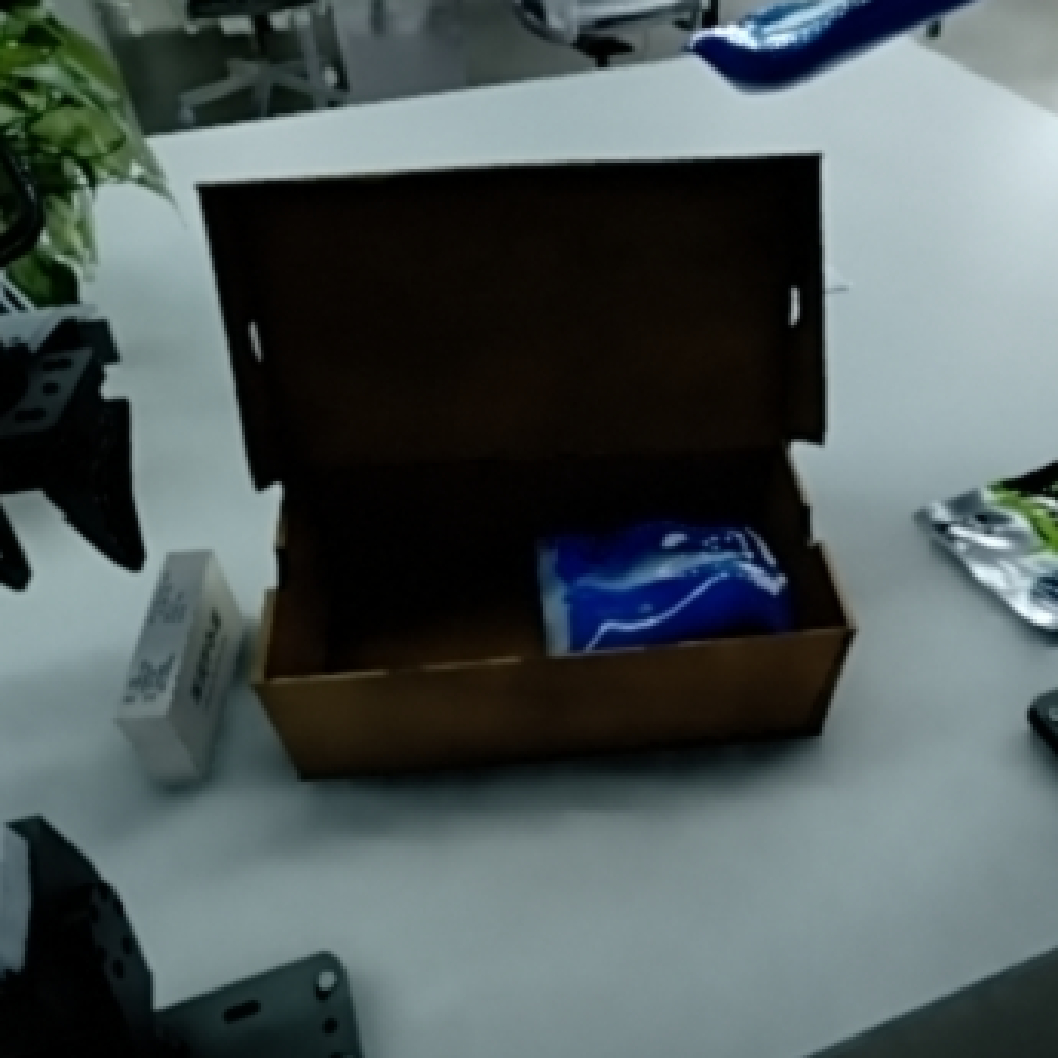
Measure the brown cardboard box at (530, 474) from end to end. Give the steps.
Actual size ≈ 31.2 cm
Endpoints: (508, 162), (551, 759)
Apparent size = √((551 - 508)² + (759 - 162)²) = 599 px
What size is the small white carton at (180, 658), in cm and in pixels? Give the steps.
Actual size ≈ 13.2 cm
Endpoints: (153, 778), (206, 549)
Apparent size = √((206 - 153)² + (778 - 549)²) = 235 px
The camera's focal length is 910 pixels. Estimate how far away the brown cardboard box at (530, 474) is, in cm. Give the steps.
Distance = focal length · actual size / apparent size = 910 · 31.2 / 599 = 47.4 cm
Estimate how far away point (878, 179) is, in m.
0.985
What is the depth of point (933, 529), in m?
0.610
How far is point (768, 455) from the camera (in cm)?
54.7
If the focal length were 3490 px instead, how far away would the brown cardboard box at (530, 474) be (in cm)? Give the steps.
Distance = focal length · actual size / apparent size = 3490 · 31.2 / 599 = 181.8 cm
